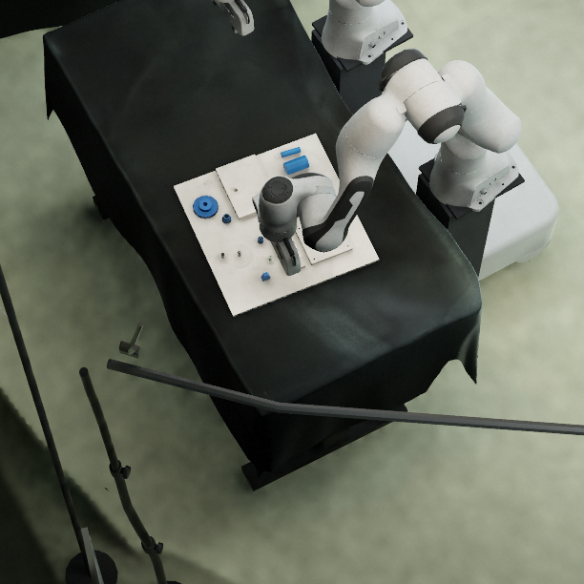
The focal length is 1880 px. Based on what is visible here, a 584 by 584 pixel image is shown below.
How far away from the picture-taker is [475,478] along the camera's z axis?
16.806 feet

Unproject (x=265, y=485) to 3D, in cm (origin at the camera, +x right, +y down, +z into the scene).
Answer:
(-7.1, 52.4, 510.9)

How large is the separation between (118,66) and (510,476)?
1.528 m

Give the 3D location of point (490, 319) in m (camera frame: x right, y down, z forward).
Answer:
(0.560, 0.077, 5.330)

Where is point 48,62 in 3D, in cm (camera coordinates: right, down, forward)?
(-63.2, -59.5, 488.6)

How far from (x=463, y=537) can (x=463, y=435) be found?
0.293 meters

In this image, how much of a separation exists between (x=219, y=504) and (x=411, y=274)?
94.5cm

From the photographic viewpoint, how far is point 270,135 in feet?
15.506

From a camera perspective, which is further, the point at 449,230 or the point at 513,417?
the point at 513,417

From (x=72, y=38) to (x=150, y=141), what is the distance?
0.370 meters

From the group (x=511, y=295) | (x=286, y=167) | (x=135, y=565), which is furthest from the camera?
(x=511, y=295)

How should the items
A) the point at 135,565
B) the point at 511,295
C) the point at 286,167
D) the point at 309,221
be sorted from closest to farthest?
the point at 309,221 → the point at 286,167 → the point at 135,565 → the point at 511,295

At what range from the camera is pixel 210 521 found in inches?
199.44

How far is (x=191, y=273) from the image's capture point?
4.553m

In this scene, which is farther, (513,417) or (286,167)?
(513,417)

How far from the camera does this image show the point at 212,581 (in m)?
4.993

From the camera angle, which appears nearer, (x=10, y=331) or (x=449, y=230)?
(x=449, y=230)

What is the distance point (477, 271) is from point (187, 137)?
35.20 inches

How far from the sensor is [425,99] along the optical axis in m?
4.009

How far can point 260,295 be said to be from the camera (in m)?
4.525

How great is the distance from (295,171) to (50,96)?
79.1cm

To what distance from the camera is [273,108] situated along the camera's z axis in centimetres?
476.0

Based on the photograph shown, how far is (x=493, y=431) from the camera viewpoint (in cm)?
518.2
